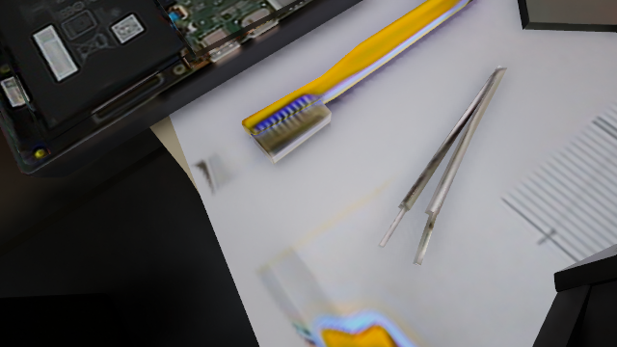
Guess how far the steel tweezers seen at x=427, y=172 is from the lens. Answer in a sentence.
In this image, the depth of the steel tweezers seen at x=427, y=172 is roughly 5.3 in.

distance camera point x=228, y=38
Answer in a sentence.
The camera is separated from point x=228, y=38 by 5.7 in.

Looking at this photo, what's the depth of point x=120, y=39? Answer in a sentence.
Along the camera's viewing axis, point x=120, y=39 is 5.7 in out.

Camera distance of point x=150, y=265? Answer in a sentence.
Judging by eye, point x=150, y=265 is 24.9 in from the camera.

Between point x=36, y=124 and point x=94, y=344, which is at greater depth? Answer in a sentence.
In terms of distance to the camera, between point x=36, y=124 and point x=94, y=344 the larger belongs to point x=94, y=344.

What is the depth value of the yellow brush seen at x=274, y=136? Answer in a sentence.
In camera coordinates, the yellow brush seen at x=274, y=136 has a depth of 5.3 in.

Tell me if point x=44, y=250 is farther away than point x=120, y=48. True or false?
true

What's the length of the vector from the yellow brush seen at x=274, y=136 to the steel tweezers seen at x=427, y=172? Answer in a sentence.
distance from the yellow brush seen at x=274, y=136 to the steel tweezers seen at x=427, y=172 is roughly 2.5 in

